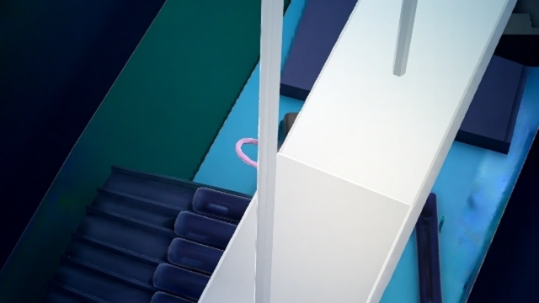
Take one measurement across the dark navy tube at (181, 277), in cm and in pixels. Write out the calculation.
Actual size ≈ 3.0 cm
Endpoints: (176, 293), (184, 269)
Size in pixels = √((184 − 176)² + (293 − 269)²) = 25 px
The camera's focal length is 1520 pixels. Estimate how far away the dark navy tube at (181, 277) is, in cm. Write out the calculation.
Depth = focal length × actual size ÷ size in pixels = 1520 × 3.0 ÷ 25 = 182.4 cm
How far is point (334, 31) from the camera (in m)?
2.256
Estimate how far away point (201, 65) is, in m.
2.340
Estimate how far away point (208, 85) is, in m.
2.321
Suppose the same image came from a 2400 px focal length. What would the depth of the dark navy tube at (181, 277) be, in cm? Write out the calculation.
Depth = focal length × actual size ÷ size in pixels = 2400 × 3.0 ÷ 25 = 288.0 cm
